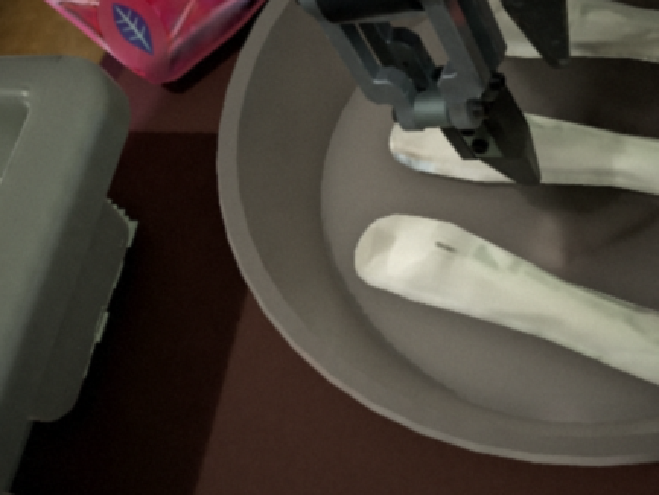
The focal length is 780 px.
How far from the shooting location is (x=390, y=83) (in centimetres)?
21.0

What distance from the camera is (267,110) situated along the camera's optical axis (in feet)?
1.033

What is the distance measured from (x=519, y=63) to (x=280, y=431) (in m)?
0.186

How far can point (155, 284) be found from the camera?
35.1 cm

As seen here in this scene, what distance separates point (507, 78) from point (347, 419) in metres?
0.160

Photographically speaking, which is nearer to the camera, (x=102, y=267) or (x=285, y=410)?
(x=285, y=410)

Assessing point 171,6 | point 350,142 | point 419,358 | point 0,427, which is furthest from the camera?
point 171,6

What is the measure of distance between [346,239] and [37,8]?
258 mm

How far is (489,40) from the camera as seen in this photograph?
0.200 metres

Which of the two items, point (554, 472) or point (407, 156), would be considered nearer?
point (554, 472)

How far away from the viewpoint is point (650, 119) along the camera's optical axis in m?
0.309

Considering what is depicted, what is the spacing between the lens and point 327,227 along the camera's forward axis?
0.329 metres

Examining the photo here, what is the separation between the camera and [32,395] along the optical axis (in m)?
0.247

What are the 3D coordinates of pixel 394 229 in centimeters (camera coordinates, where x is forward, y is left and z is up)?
(30.1, -2.5, 0.7)

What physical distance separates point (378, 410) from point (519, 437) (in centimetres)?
4.2

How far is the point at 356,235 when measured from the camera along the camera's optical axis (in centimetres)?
32.4

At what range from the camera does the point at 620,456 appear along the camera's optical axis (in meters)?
0.206

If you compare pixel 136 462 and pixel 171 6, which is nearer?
pixel 136 462

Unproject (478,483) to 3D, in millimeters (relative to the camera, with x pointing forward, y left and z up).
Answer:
(273, -52, -83)

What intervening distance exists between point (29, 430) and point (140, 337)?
59mm

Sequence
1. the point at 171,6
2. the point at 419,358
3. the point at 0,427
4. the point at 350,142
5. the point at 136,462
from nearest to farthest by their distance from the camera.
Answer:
the point at 0,427
the point at 419,358
the point at 136,462
the point at 350,142
the point at 171,6

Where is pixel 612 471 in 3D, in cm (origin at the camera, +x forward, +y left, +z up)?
(26.2, -9.6, -7.6)

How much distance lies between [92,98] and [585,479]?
8.40 inches
